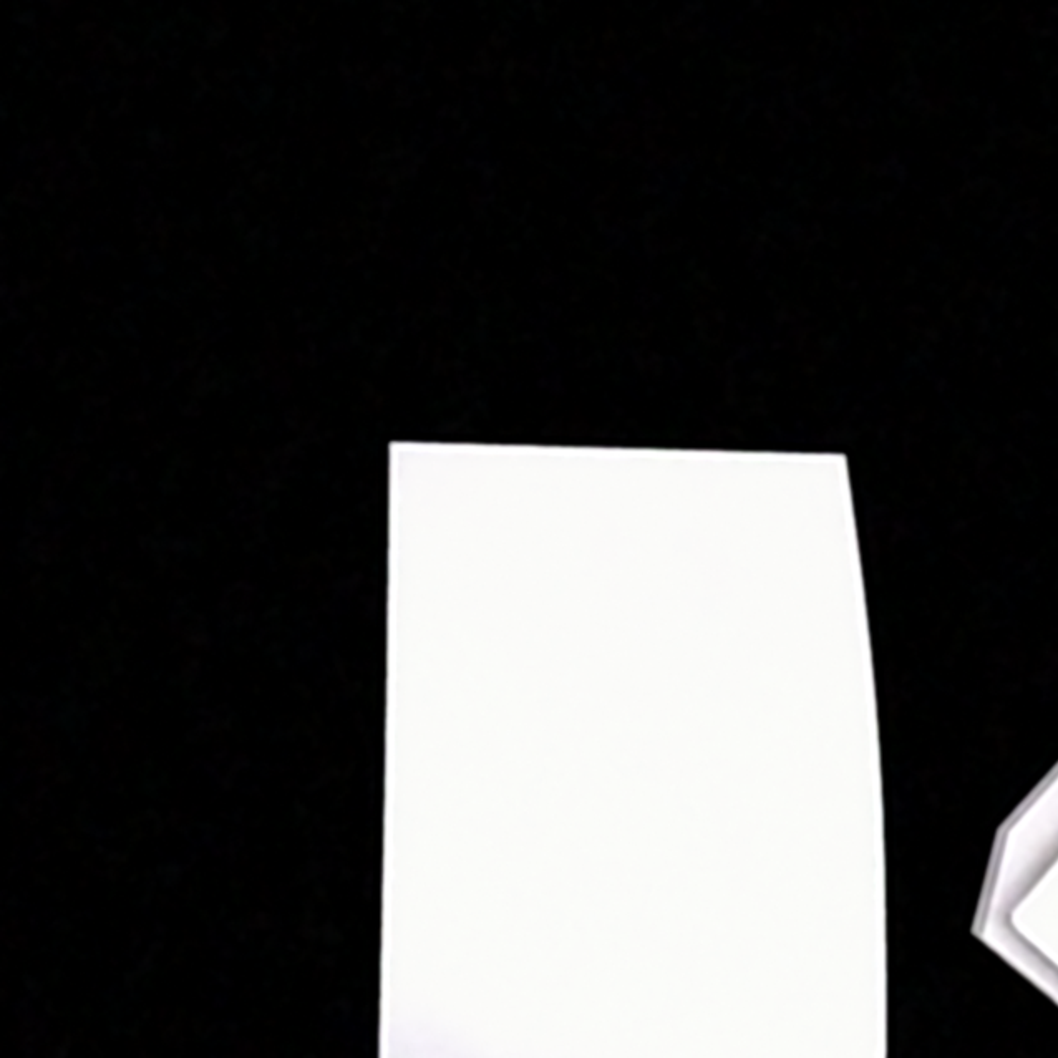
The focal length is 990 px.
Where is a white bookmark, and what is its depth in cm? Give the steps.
Position in the image: (569, 763)
Edges: (381, 960), (883, 960)
Apparent span = 883 - 381 = 502 px
Actual span ≈ 6.8 cm
Distance = focal length × actual span / apparent span = 990 × 6.8 / 502 = 13.4 cm
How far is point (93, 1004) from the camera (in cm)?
13.5
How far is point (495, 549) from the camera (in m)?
0.140
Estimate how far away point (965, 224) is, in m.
0.147
